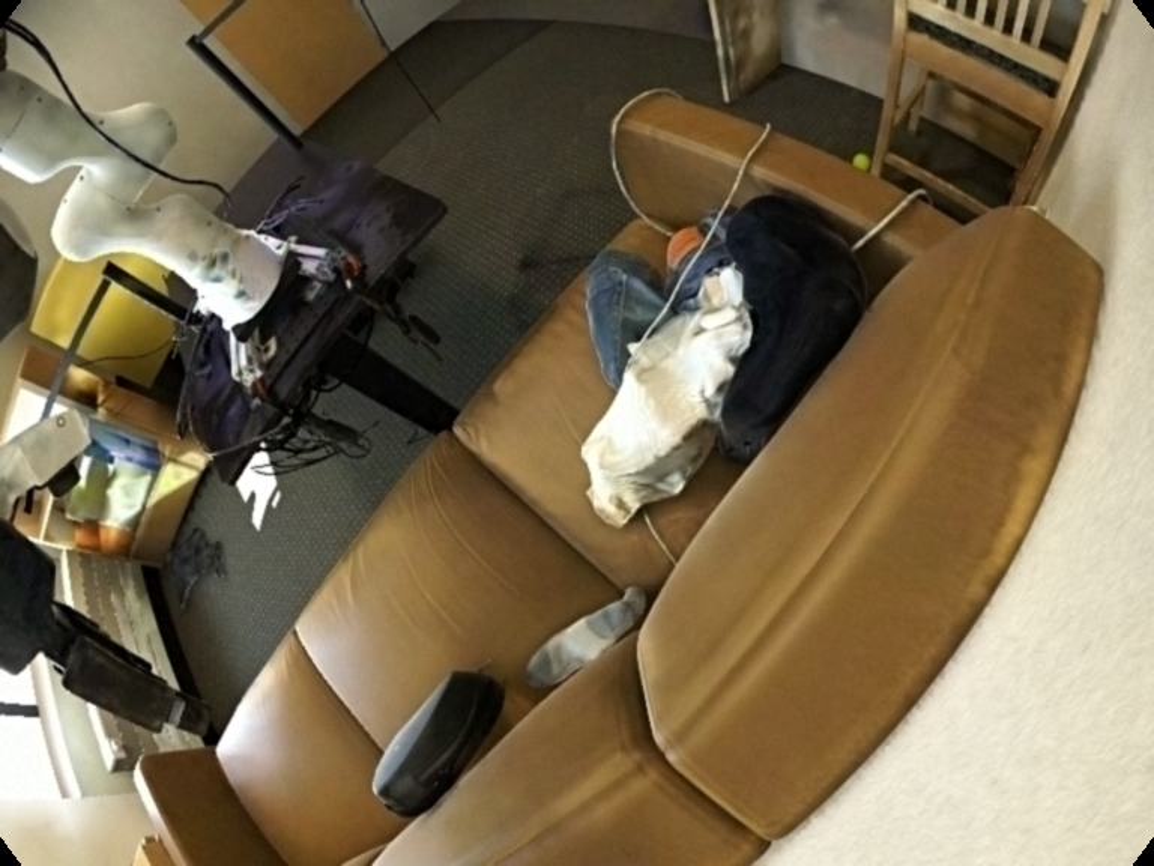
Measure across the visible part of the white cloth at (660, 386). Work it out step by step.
Actual span ~ 14.8 cm
Edges: (629, 369), (718, 419)
Span in pixels = sqrt((718 - 629)**2 + (419 - 369)**2) = 102 px
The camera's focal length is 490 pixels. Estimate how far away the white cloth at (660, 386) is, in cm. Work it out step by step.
Depth = focal length * actual span / span in pixels = 490 * 14.8 / 102 = 71.1 cm
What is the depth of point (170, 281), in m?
1.064
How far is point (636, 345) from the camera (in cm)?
69.3
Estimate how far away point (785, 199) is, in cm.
56.2
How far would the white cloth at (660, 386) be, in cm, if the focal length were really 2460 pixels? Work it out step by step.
Depth = focal length * actual span / span in pixels = 2460 * 14.8 / 102 = 356.9 cm
